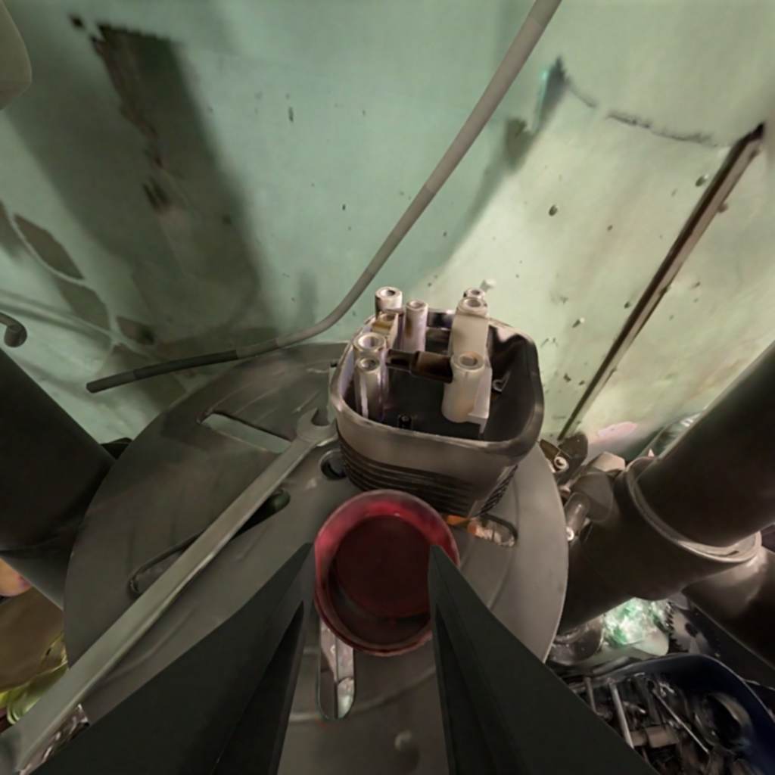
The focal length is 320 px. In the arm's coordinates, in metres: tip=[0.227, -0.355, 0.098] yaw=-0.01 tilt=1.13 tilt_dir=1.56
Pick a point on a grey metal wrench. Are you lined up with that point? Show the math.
Grey metal wrench: pixel (171, 585)
Going straight down, the gripper lands at: (375, 606)
Gap right in the picture ~ -0.095 m
Gap up in the picture ~ 0.008 m
Picture right, in the arm's axes = (cos(yaw), sin(yaw)) = (cos(-0.01), sin(-0.01)) = (1.000, -0.010)
Picture up, in the arm's axes = (-sin(yaw), cos(yaw)) = (0.010, 1.000)
Move = gap right * picture right + gap up * picture up = -0.095 * (1.000, -0.010) + 0.008 * (0.010, 1.000) = (-0.095, 0.009) m
Goal = tip + move = (0.227, -0.355) + (-0.095, 0.009) = (0.132, -0.346) m
Distance to move = sqrt((-0.095)**2 + 0.009**2) = 0.095 m
Lined up (within 0.02 m)? 0.095 >= 0.02, so no
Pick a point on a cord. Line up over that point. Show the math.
Cord: pixel (508, 64)
Going straight down, the gripper lands at: (375, 606)
Gap right in the picture ~ 0.054 m
Gap up in the picture ~ 0.159 m
Picture right, in the arm's axes = (cos(yaw), sin(yaw)) = (cos(-0.01), sin(-0.01)) = (1.000, -0.010)
Picture up, in the arm's axes = (-sin(yaw), cos(yaw)) = (0.010, 1.000)
Move = gap right * picture right + gap up * picture up = 0.054 * (1.000, -0.010) + 0.159 * (0.010, 1.000) = (0.056, 0.158) m
Goal = tip + move = (0.227, -0.355) + (0.056, 0.158) = (0.283, -0.197) m
Distance to move = sqrt(0.056**2 + 0.158**2) = 0.168 m
Lined up to begin with (within 0.02 m)? 0.168 >= 0.02, so no
